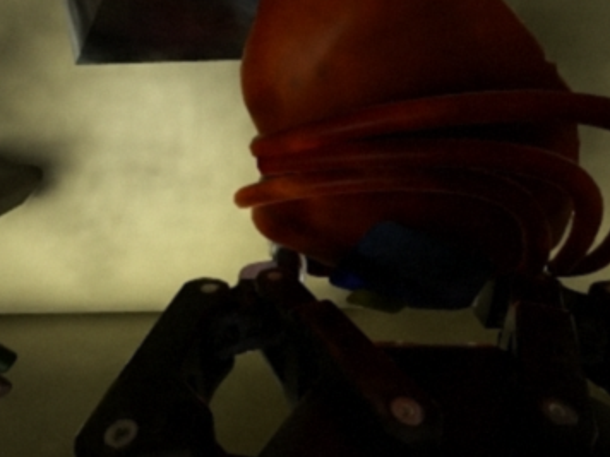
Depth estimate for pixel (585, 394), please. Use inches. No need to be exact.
Approx. 3 in.
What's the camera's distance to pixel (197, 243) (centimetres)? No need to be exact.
Approx. 24 cm.
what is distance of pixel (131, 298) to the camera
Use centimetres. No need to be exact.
Approx. 25 cm.
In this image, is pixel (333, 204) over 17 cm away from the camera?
No.
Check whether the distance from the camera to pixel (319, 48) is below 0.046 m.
No.
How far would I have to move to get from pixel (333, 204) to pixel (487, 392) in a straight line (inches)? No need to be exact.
Approx. 2 in.
